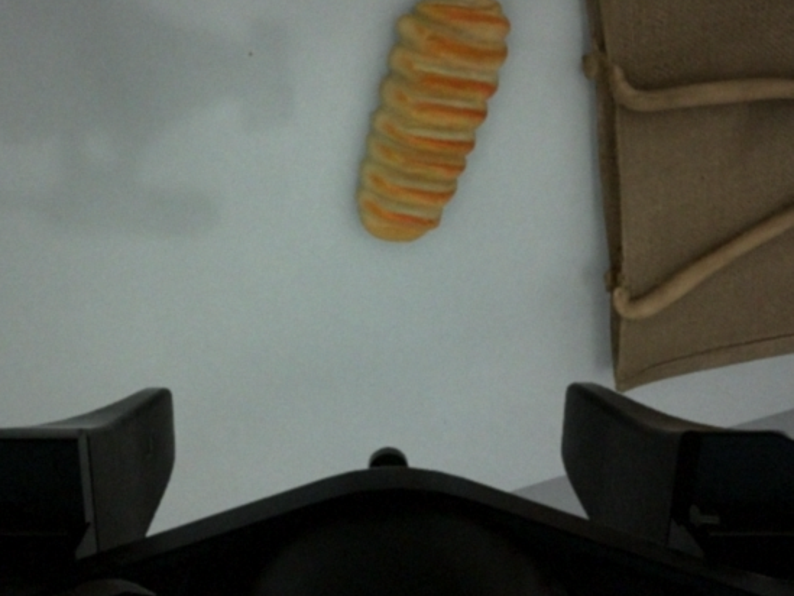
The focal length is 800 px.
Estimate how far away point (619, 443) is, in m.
0.17
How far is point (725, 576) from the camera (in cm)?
12.0
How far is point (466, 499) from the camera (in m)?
0.11
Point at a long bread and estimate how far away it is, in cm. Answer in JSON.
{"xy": [433, 45], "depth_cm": 45.0}
